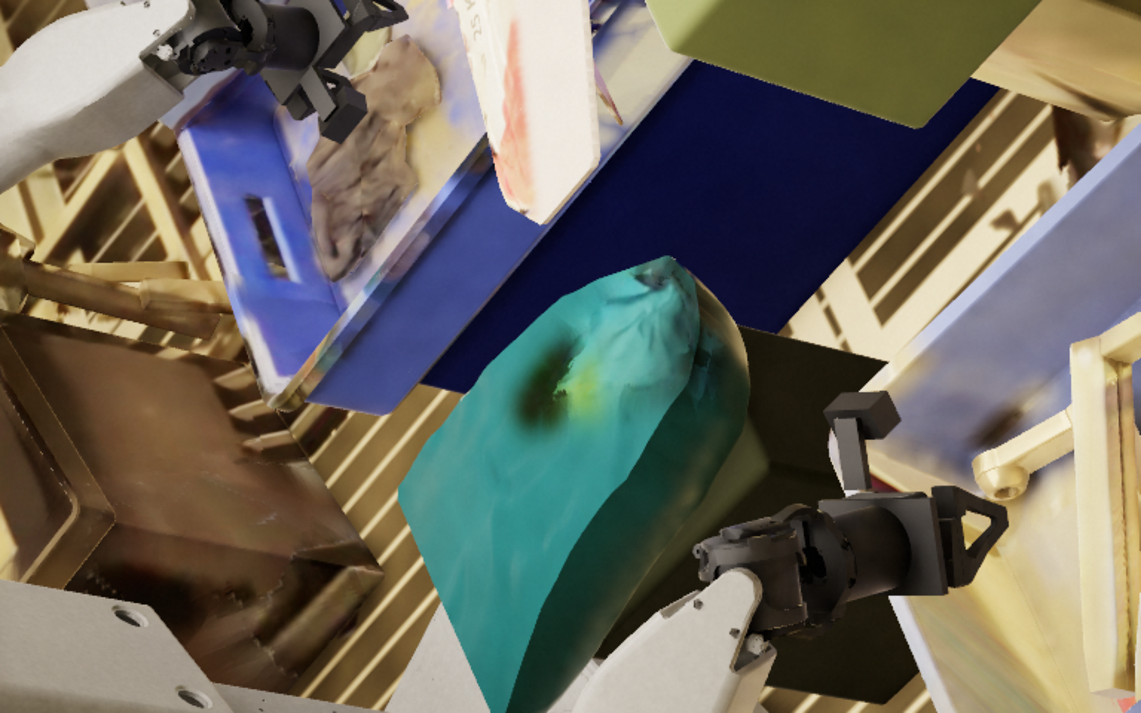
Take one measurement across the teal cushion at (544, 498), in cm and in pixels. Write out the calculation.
Real span ~ 36.1 cm
Endpoints: (453, 629), (699, 280)
Apparent span = sqrt((699 - 453)**2 + (629 - 280)**2) = 427 px
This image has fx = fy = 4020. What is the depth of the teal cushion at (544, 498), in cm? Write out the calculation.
Distance = focal length * real span / apparent span = 4020 * 36.1 / 427 = 339.9 cm
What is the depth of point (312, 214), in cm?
373.4
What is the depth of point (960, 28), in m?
2.797
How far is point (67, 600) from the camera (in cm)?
321.6
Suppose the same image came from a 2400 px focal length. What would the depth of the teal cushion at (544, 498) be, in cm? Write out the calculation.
Distance = focal length * real span / apparent span = 2400 * 36.1 / 427 = 202.9 cm
